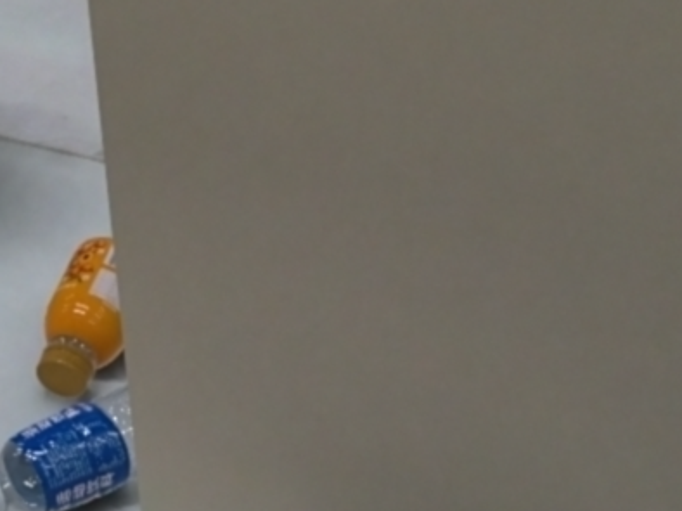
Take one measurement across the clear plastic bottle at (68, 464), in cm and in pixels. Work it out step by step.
Actual span ≈ 6.6 cm
Edges: (48, 416), (85, 502)
Span in pixels = √((85 - 48)² + (502 - 416)²) = 94 px
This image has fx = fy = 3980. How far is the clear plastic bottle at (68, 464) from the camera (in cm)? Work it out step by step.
Depth = focal length × actual span / span in pixels = 3980 × 6.6 / 94 = 279.4 cm
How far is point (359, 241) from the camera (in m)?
1.949
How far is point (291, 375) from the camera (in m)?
2.020
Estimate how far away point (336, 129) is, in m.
1.916
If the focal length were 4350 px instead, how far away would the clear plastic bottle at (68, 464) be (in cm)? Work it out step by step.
Depth = focal length × actual span / span in pixels = 4350 × 6.6 / 94 = 305.4 cm
